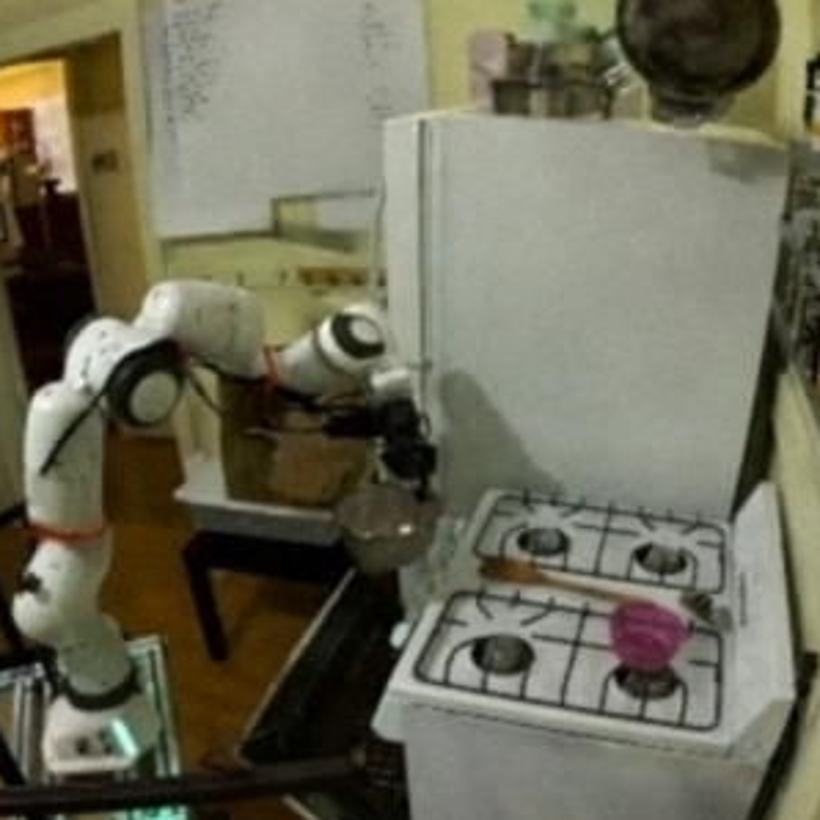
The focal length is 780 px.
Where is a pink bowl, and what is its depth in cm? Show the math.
Position in the image: (631, 639)
Edge pixels: (611, 637), (684, 637)
Span in pixels = 684 - 611 = 73 px
True span: about 11.2 cm
Depth = focal length * true span / span in pixels = 780 * 11.2 / 73 = 119.7 cm
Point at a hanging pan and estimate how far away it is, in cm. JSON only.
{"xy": [705, 1], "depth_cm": 91.6}
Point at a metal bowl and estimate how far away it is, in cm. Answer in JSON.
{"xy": [389, 518], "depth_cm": 132.6}
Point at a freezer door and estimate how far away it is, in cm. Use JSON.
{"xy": [411, 207], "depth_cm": 138.7}
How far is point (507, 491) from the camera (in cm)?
168.1
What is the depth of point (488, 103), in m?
1.552
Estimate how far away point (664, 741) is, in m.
1.064
